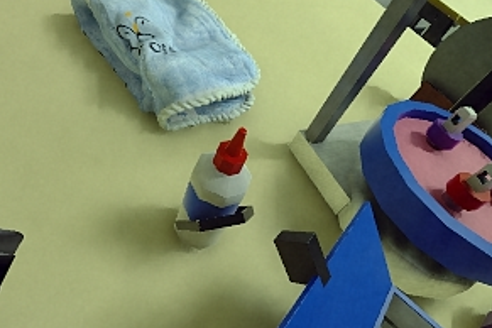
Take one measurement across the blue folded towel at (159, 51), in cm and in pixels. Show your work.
Actual size ≈ 11.2 cm
Opposite edges: (122, 79), (214, 11)
Apparent size = √((214 − 122)² + (79 − 11)²) = 114 px
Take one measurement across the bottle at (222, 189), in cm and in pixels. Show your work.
Actual size ≈ 3.2 cm
Opposite edges: (189, 178), (243, 196)
Apparent size = √((243 − 189)² + (196 − 178)²) = 57 px
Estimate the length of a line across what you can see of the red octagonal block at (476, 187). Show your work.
Actual size ≈ 2.5 cm
Opposite edges: (467, 172), (486, 204)
Apparent size = √((486 − 467)² + (204 − 172)²) = 37 px
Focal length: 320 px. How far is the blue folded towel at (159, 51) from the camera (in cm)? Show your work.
Distance from the camera = focal length × actual size ÷ apparent size = 320 × 11.2 ÷ 114 = 31.4 cm
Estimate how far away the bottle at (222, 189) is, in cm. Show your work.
Distance from the camera = focal length × actual size ÷ apparent size = 320 × 3.2 ÷ 57 = 18.0 cm
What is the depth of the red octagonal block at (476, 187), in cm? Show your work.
Distance from the camera = focal length × actual size ÷ apparent size = 320 × 2.5 ÷ 37 = 21.6 cm
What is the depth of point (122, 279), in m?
0.190
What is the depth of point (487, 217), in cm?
23.5
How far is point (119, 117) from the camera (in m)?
0.265
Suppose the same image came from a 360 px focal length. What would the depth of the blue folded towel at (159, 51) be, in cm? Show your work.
Distance from the camera = focal length × actual size ÷ apparent size = 360 × 11.2 ÷ 114 = 35.4 cm
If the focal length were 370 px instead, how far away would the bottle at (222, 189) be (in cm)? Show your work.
Distance from the camera = focal length × actual size ÷ apparent size = 370 × 3.2 ÷ 57 = 20.8 cm
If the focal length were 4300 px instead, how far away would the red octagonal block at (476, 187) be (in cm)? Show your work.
Distance from the camera = focal length × actual size ÷ apparent size = 4300 × 2.5 ÷ 37 = 290.5 cm
